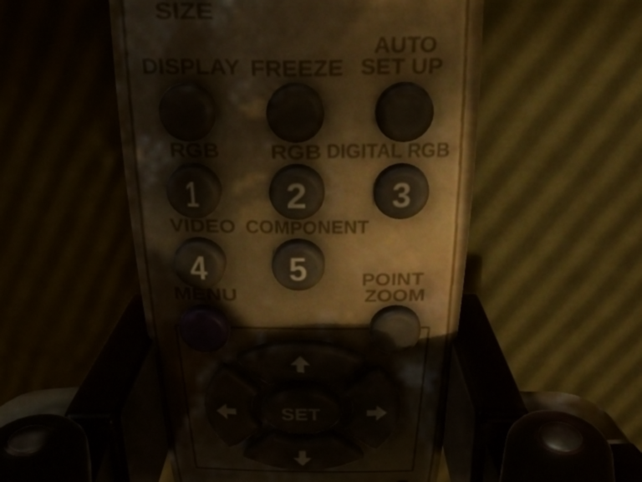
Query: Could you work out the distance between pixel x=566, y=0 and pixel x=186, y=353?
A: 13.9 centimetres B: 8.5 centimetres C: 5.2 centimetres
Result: B: 8.5 centimetres
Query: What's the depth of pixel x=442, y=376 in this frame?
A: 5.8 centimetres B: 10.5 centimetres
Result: B: 10.5 centimetres
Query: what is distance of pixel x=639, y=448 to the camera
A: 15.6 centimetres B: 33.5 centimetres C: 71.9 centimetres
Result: A: 15.6 centimetres
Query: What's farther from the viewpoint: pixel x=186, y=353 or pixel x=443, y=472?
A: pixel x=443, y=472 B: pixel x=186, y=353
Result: A: pixel x=443, y=472
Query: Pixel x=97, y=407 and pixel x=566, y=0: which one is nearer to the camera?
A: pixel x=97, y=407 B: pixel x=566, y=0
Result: A: pixel x=97, y=407
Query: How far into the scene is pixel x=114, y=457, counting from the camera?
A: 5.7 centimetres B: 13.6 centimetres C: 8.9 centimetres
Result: C: 8.9 centimetres
